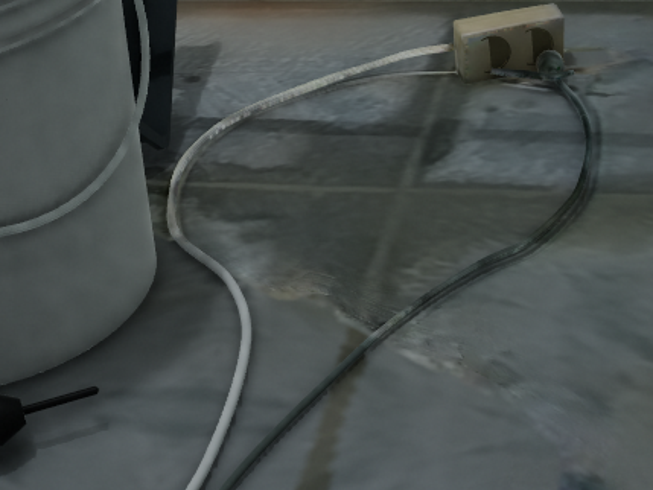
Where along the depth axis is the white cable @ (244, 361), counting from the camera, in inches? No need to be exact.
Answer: 38 inches
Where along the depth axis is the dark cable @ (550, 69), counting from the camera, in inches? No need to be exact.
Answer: 50 inches
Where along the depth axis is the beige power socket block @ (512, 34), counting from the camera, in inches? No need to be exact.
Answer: 50 inches
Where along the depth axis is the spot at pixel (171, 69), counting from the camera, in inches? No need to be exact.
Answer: 49 inches
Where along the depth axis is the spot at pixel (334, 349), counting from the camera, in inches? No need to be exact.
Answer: 38 inches
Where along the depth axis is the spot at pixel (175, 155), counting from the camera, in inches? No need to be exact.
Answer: 49 inches
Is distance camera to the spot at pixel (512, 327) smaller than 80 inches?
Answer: Yep
